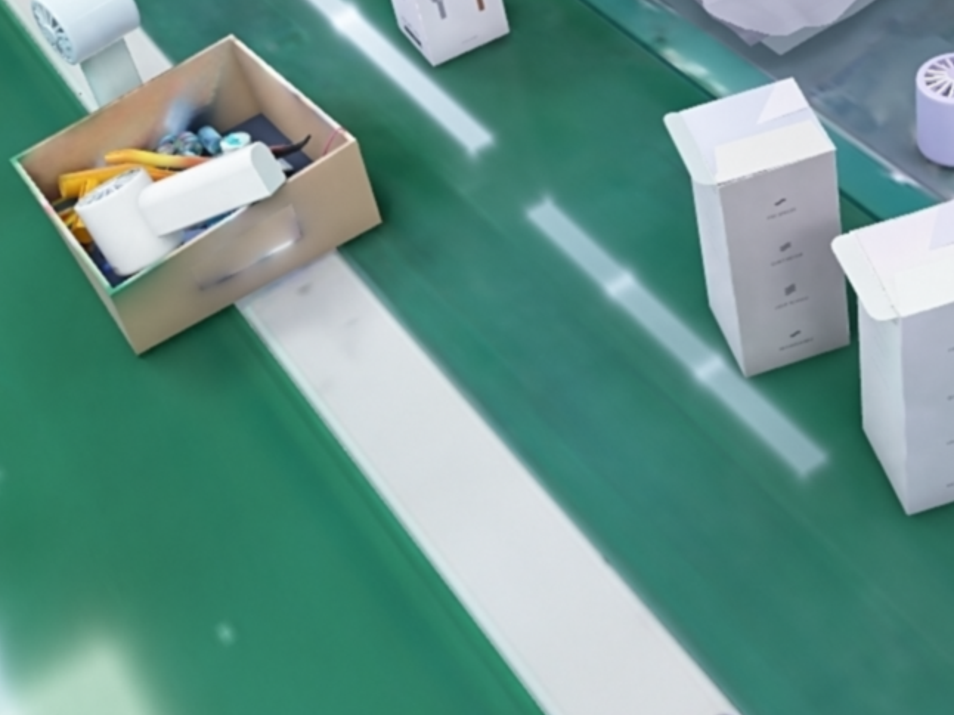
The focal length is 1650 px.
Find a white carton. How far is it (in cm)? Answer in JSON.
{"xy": [764, 272], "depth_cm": 98.4}
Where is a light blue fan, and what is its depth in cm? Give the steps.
Location: (93, 21)
Endpoints: (60, 56), (138, 12)
Size in pixels = √((138 - 60)² + (56 - 12)²) = 90 px
True size ≈ 7.0 cm
Distance from the camera = focal length · true size / size in pixels = 1650 · 7.0 / 90 = 128.3 cm
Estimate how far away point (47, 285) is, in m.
1.214
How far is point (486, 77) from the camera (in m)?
1.318
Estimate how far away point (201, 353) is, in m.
1.135
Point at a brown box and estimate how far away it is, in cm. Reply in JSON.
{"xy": [250, 83], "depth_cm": 129.2}
